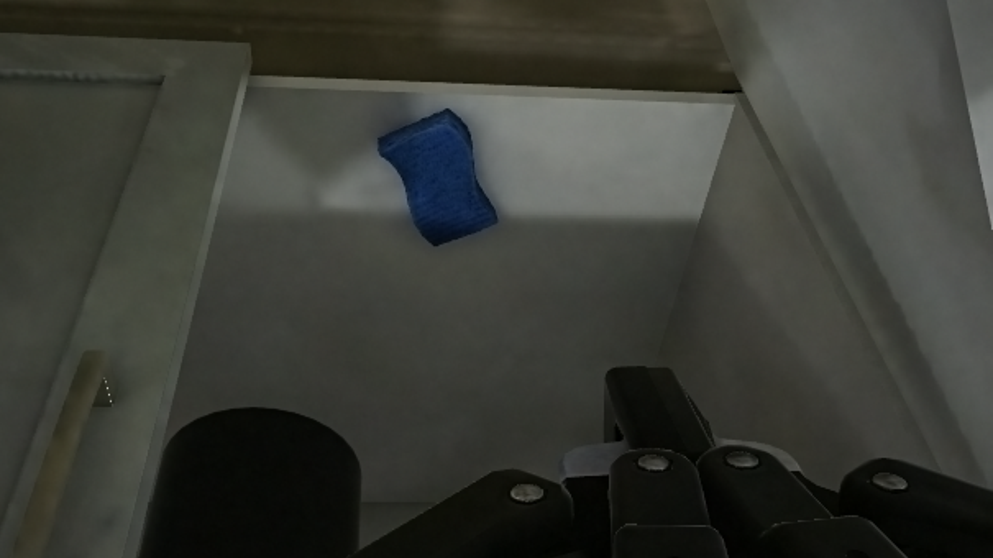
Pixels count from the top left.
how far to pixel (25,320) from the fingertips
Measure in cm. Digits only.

44.6

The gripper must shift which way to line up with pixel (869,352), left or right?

right

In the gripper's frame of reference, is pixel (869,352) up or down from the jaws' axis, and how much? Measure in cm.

down by 12.6

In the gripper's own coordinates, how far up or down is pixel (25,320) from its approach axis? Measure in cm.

down by 9.3

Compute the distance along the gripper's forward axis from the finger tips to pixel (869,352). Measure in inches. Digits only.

14.5

